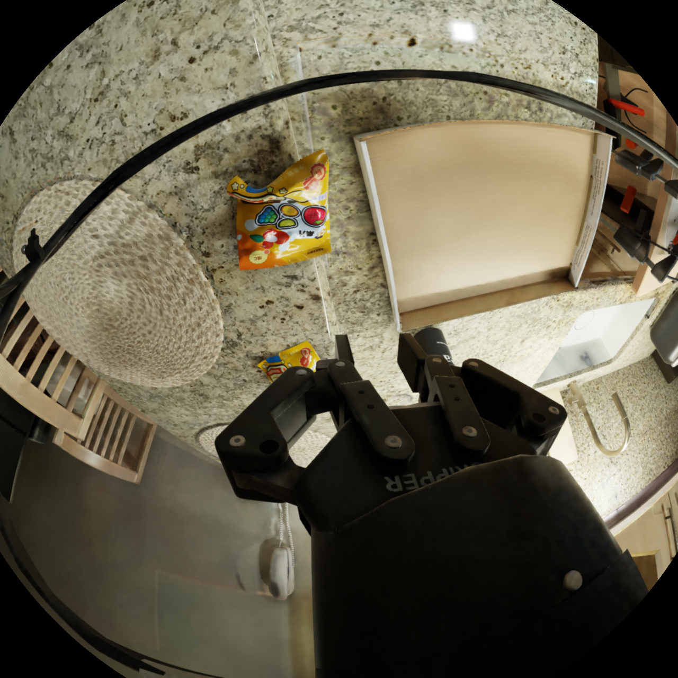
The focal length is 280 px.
1. Which way to the spot at pixel column 302, row 73 from the tool tip, left or right?
a: right b: left
b: left
2. Which way to the yellow-orange sachet @ column 278, row 207 from the tool tip, left or right?
a: right b: left
b: left
3. Which way to the spot at pixel column 180, row 331 from the tool tip, left or right?
a: left b: right
a: left
4. Which way to the spot at pixel column 500, row 141 from the tool tip, left or right?
a: left b: right
b: right
5. Measure how far the yellow-orange sachet @ column 278, row 207 sits above or below the gripper's centerline in the wrist view.
a: 9.4 cm down b: 9.4 cm up
b: 9.4 cm up
6. Would moving the gripper 4.2 cm in its pointing direction leave it still before the yellow-orange sachet @ column 278, row 207?
a: No b: Yes
b: Yes
